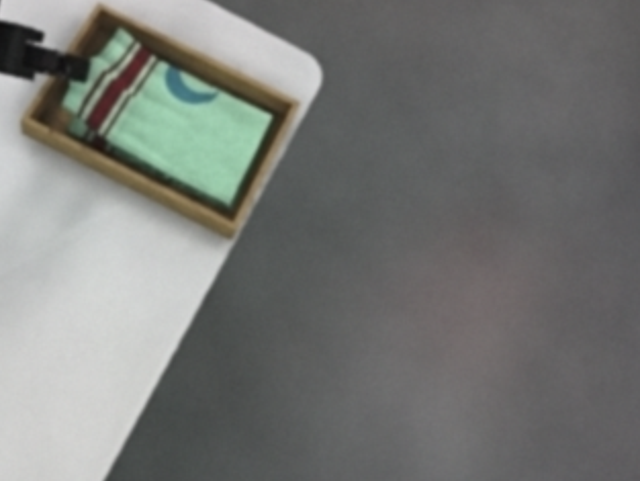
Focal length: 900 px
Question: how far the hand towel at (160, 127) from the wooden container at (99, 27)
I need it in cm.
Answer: Approximately 18 centimeters.

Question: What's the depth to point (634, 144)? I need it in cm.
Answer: The depth is 233 centimeters.

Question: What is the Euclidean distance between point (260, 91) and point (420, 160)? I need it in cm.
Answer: Approximately 104 centimeters.

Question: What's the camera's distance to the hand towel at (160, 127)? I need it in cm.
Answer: It's roughly 111 centimeters from the lens.

